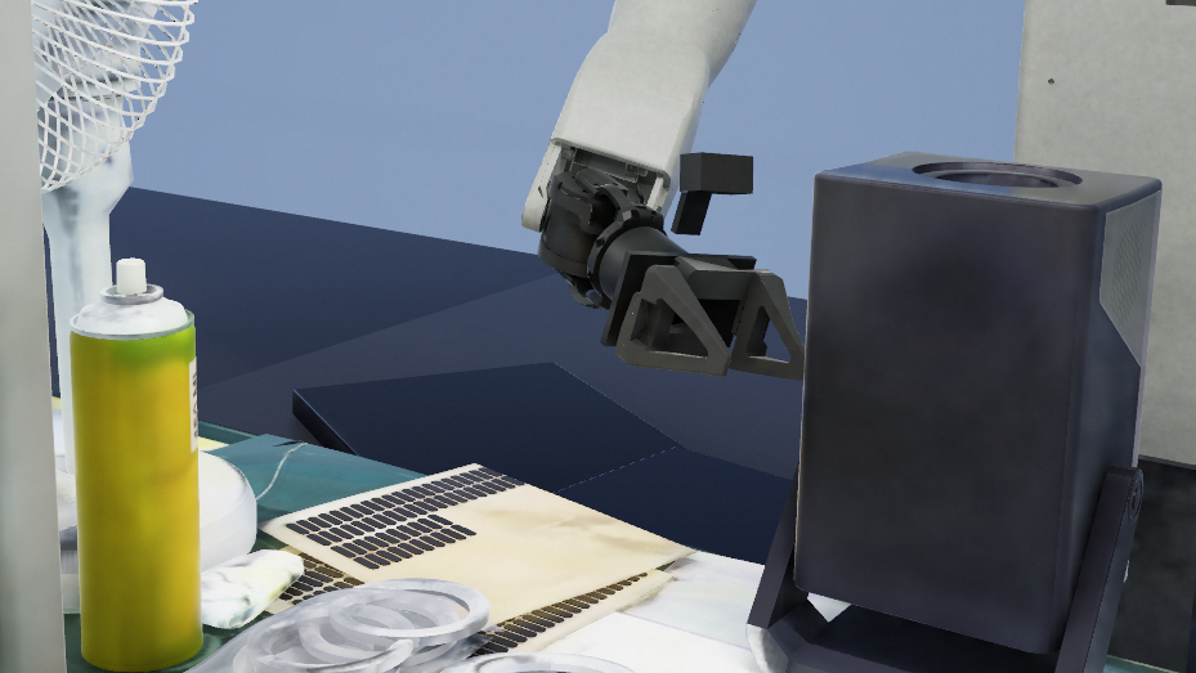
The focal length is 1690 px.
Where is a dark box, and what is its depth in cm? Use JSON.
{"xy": [1025, 449], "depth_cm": 80.7}
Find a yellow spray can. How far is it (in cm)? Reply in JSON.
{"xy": [116, 412], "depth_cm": 85.5}
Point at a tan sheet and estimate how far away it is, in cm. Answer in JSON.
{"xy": [355, 534], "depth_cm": 105.7}
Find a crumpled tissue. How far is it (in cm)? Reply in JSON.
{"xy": [232, 599], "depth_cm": 94.2}
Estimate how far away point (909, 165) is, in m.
0.897
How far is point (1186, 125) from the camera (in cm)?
109.0
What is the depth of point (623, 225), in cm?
113.8
